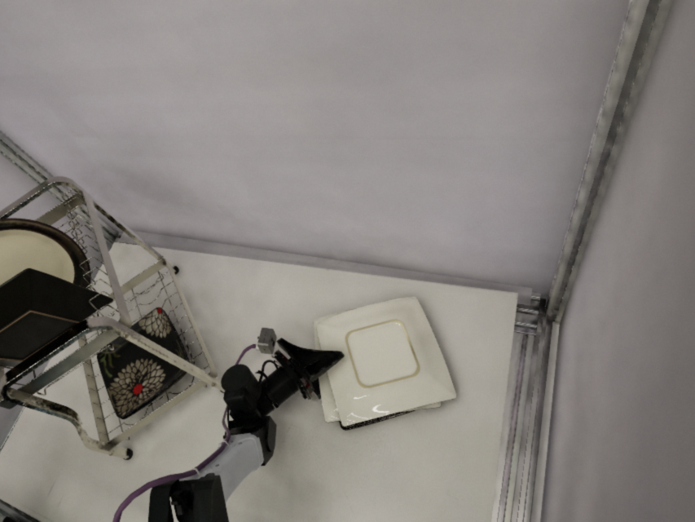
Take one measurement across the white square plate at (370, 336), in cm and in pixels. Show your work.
True size: about 21.6 cm
Opposite edges: (327, 373), (438, 344)
Size in the image = sqrt((438 - 327)^2 + (373 - 344)^2) = 115 px
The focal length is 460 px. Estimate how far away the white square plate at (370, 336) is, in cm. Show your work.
Depth = focal length * true size / size in the image = 460 * 21.6 / 115 = 86.4 cm
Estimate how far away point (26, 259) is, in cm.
79.1
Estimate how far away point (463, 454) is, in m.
0.796
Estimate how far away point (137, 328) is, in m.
1.081
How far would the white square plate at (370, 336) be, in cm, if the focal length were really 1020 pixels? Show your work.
Depth = focal length * true size / size in the image = 1020 * 21.6 / 115 = 191.6 cm
